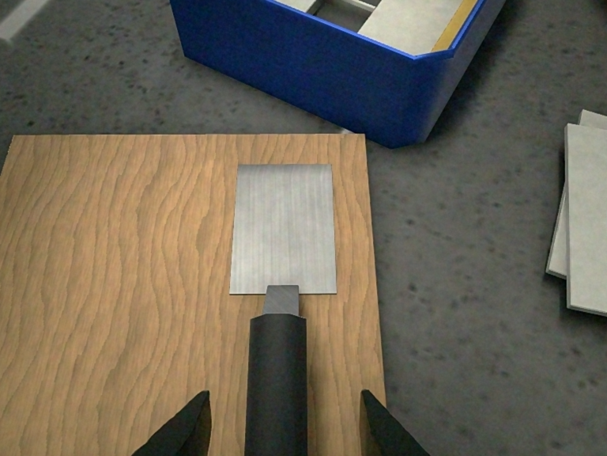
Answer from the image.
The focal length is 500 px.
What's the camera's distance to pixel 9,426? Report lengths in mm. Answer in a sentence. It's 141 mm away.
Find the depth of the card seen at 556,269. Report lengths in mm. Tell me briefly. Estimated at 162 mm.
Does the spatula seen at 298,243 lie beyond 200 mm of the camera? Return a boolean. false
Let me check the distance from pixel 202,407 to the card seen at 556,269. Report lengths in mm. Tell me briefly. About 121 mm.
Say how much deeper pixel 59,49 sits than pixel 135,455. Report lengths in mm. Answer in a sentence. It's 138 mm deeper.
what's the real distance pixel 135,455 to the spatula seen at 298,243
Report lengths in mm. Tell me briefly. approx 93 mm
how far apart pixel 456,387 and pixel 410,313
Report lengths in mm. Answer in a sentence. That's roughly 26 mm.
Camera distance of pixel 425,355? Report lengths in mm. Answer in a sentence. The depth is 159 mm.
